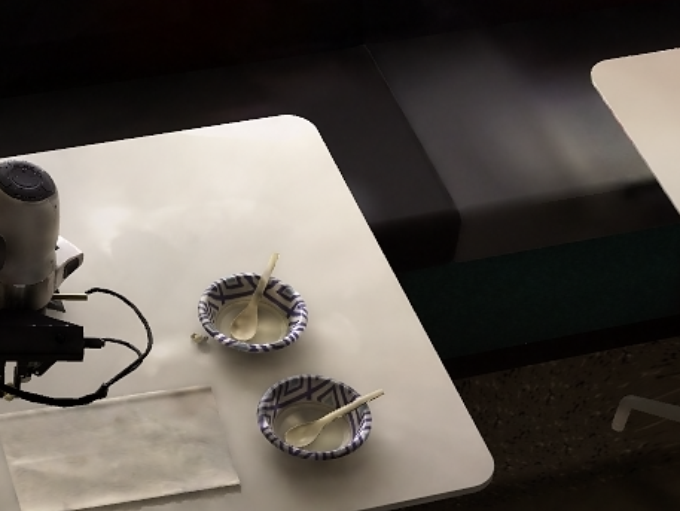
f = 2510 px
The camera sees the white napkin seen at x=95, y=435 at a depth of 3.25 meters.
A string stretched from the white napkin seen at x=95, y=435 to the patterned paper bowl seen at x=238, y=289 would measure 0.33 meters.
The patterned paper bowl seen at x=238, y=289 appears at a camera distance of 3.45 meters.
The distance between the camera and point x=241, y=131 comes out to 3.73 meters.
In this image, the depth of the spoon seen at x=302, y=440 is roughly 3.29 meters.
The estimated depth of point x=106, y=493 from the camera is 3.18 meters.
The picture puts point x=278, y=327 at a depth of 3.44 meters.
